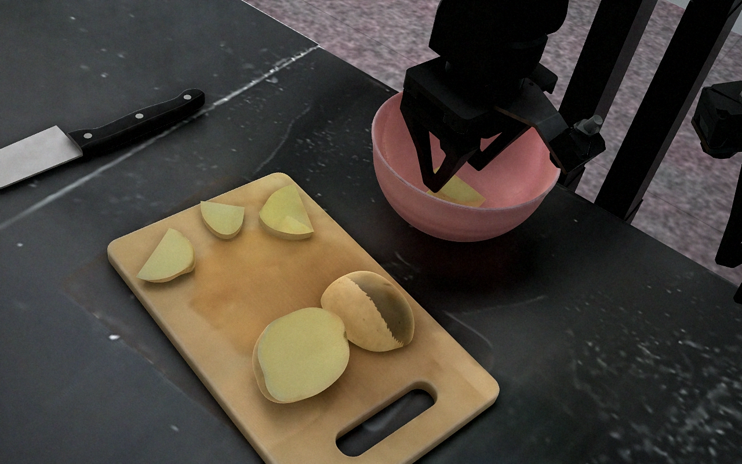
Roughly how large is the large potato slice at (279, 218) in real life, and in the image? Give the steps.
Physical size ~ 3.8 cm
Opposite edges: (261, 227), (304, 208)
Size in the image = sqrt((304 - 261)**2 + (227 - 208)**2) = 47 px
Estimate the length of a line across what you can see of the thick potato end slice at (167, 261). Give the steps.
Physical size ~ 2.8 cm
Opposite edges: (153, 251), (184, 273)
Size in the image = sqrt((184 - 153)**2 + (273 - 251)**2) = 38 px
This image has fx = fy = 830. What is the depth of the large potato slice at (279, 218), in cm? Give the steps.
Depth = focal length * physical size / size in the image = 830 * 3.8 / 47 = 67.1 cm
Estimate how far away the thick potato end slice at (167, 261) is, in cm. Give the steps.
Depth = focal length * physical size / size in the image = 830 * 2.8 / 38 = 61.2 cm
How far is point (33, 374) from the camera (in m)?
0.526
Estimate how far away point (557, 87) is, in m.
2.418
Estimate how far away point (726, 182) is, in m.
2.222
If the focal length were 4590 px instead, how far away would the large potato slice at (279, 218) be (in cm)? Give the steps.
Depth = focal length * physical size / size in the image = 4590 * 3.8 / 47 = 371.1 cm
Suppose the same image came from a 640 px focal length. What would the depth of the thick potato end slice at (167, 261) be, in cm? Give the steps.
Depth = focal length * physical size / size in the image = 640 * 2.8 / 38 = 47.2 cm
